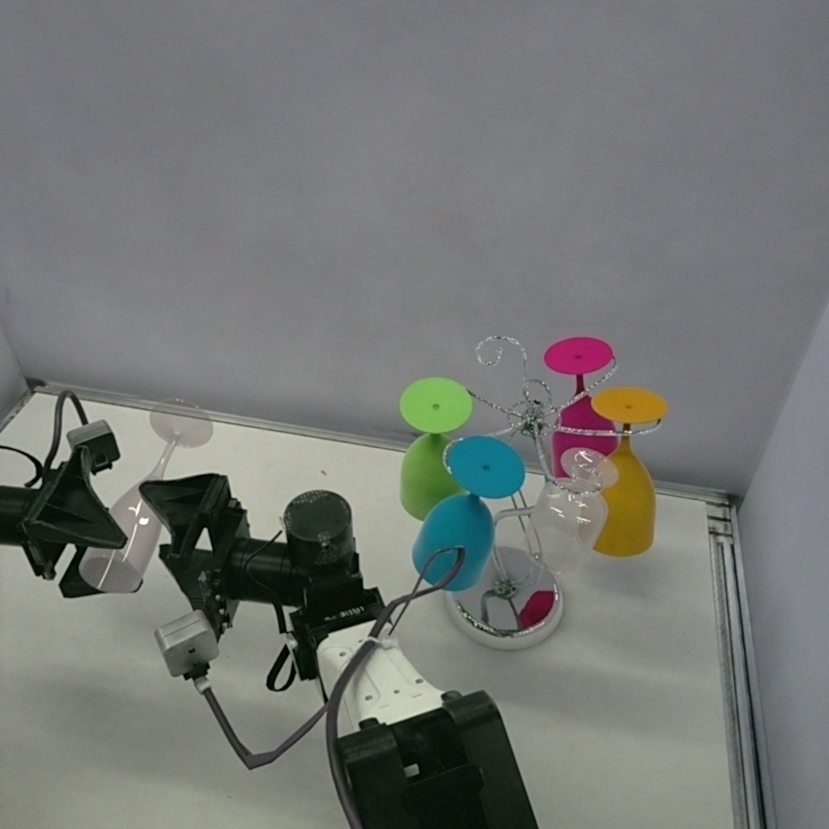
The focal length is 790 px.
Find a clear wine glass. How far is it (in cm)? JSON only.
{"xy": [568, 517], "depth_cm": 74.5}
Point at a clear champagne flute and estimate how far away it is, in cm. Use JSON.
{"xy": [135, 521], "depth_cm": 72.4}
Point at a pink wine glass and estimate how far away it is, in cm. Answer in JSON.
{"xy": [592, 352], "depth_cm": 87.7}
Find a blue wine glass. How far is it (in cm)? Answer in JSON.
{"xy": [475, 458], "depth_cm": 75.9}
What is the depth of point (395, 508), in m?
1.158
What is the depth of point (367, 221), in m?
1.024
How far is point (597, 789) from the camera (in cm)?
86.0
